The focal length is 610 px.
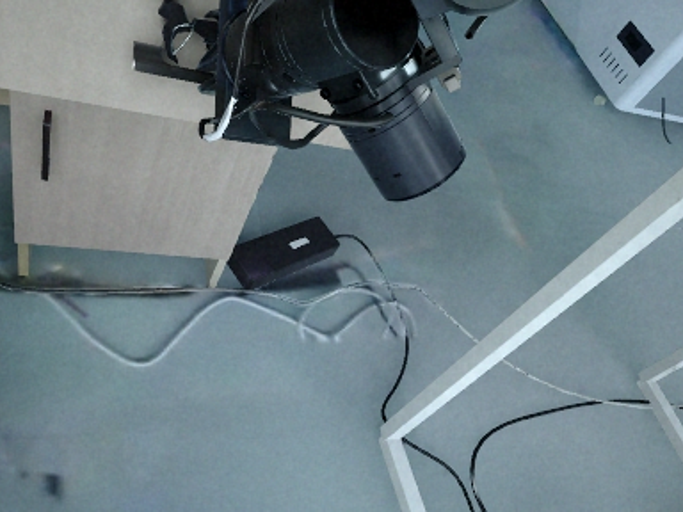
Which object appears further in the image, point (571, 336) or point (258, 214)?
point (571, 336)

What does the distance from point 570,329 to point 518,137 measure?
27.24 inches

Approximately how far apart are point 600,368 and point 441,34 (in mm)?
1294

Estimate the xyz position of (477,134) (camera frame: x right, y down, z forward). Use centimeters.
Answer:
(40.2, -36.1, 180.6)

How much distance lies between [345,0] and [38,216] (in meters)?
0.725

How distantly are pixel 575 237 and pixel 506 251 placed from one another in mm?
280

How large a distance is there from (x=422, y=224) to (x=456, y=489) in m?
0.624

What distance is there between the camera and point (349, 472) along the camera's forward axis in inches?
40.18

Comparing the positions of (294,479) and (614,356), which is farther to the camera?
(614,356)

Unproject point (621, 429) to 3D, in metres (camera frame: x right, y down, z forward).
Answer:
(0.603, 0.374, 1.326)

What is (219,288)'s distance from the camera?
1.123m

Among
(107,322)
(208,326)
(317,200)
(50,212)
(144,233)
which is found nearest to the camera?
(50,212)

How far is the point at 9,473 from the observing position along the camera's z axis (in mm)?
821

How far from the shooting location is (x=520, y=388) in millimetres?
1281

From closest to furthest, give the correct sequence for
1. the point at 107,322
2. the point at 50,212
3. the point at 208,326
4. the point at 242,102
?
the point at 242,102 < the point at 50,212 < the point at 107,322 < the point at 208,326

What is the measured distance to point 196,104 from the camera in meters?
0.502

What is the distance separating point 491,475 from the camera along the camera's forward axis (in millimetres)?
1127

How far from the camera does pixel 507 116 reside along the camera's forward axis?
193.8 centimetres

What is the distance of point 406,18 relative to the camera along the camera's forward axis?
30.9 cm

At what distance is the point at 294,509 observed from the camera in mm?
947

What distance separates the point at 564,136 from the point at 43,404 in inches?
68.19

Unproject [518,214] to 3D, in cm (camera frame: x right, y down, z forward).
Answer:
(47.6, -11.3, 164.7)
